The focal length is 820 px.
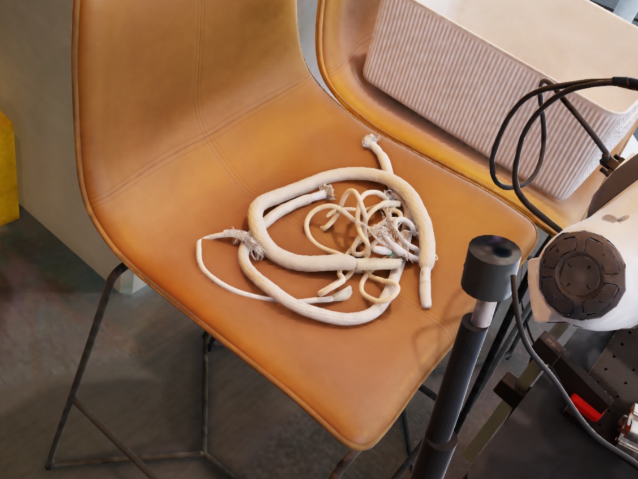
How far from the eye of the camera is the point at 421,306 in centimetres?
99.5

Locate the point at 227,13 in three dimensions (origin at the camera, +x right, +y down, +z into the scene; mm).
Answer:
(-111, -275, 1000)

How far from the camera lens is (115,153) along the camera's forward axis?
3.034ft

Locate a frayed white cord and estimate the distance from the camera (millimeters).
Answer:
(384, 232), 995 millimeters

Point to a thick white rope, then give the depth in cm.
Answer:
(277,258), 97.3 cm

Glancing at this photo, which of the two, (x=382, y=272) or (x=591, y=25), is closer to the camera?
(x=382, y=272)

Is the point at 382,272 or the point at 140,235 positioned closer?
the point at 140,235

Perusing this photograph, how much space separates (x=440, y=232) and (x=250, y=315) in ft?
0.999

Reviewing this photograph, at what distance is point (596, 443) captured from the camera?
2.885 ft

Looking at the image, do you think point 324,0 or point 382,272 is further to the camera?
point 324,0

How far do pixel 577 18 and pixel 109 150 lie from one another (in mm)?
777

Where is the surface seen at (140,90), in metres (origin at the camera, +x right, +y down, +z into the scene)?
(-0.202, -0.168, 0.930)

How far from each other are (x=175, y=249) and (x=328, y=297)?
0.608ft

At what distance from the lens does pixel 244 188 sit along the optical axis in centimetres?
106.9

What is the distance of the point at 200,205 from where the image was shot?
1019 millimetres

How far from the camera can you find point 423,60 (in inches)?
45.27

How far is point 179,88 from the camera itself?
39.27 inches

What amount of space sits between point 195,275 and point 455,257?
340 mm

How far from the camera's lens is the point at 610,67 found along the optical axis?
1.282 metres
